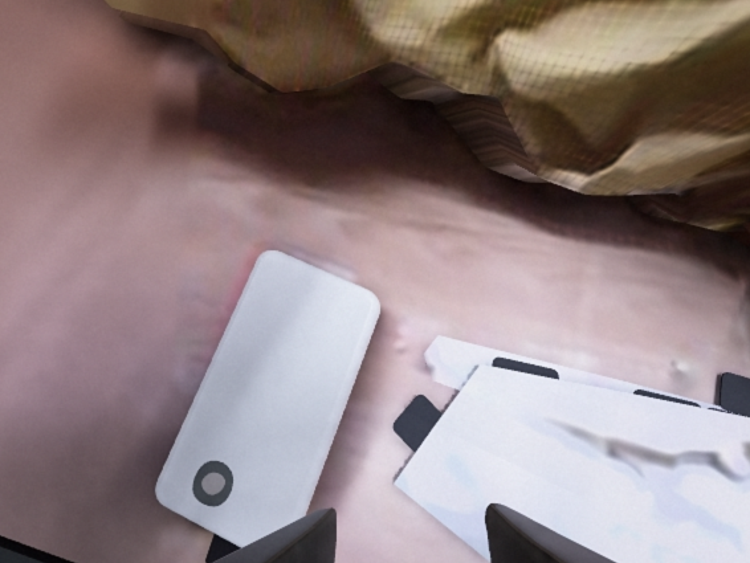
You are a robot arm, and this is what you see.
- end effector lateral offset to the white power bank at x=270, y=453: 74mm to the left.
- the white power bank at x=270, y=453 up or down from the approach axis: Down.
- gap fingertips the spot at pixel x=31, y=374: 258mm.
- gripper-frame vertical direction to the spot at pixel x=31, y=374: Up.
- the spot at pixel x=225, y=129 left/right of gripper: Left.
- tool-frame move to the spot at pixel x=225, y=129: 132mm to the left / 198mm up / 107mm forward.
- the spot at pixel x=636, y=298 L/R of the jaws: Right.
